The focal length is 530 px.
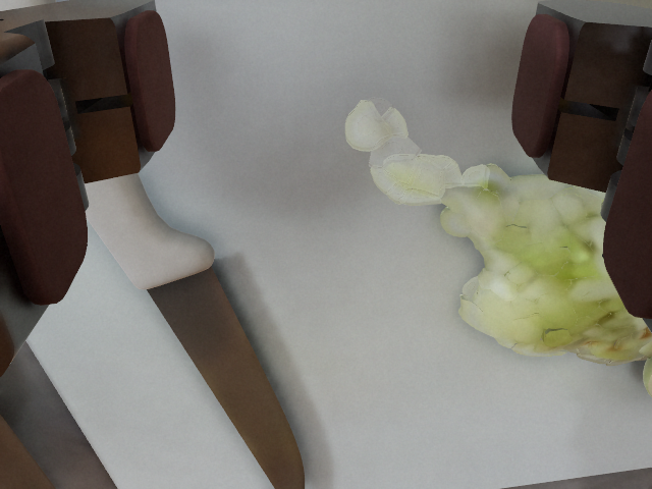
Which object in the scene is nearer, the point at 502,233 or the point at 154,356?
the point at 502,233

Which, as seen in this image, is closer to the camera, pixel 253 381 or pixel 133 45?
pixel 133 45

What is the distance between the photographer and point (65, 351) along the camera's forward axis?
0.281 metres

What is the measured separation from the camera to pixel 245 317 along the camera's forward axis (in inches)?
10.66

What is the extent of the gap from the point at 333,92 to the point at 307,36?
0.078ft

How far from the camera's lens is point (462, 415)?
1.009 ft

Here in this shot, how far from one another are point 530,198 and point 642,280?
0.171 metres

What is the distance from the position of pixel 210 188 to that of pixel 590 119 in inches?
6.51

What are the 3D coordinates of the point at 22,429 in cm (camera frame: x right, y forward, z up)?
(-18.7, 32.4, -11.4)

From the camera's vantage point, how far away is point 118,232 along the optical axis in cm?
22.6

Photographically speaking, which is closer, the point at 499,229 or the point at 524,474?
the point at 499,229

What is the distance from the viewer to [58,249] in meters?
0.074

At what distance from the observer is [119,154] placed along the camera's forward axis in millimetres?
116

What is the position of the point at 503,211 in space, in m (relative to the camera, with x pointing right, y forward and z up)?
(0.078, 0.229, 0.014)

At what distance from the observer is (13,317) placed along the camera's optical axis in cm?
6.5

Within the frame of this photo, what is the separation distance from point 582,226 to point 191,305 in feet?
0.597

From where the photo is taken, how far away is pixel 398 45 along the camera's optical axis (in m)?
0.205
